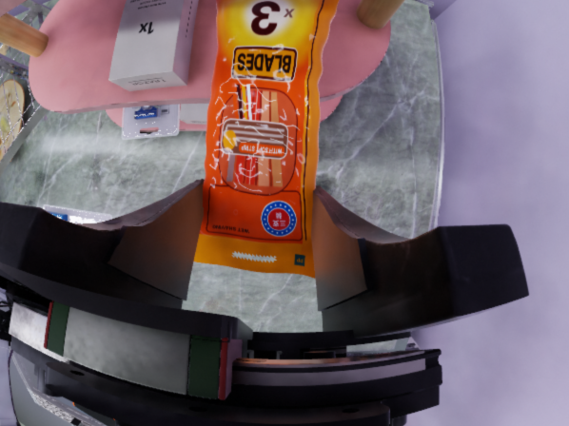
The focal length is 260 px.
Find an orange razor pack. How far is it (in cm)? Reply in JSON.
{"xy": [268, 48], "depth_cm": 11.8}
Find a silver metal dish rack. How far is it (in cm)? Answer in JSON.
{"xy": [32, 122], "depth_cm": 31.3}
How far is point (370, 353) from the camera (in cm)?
42.2
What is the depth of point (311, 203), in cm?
13.6
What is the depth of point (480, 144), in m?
0.346
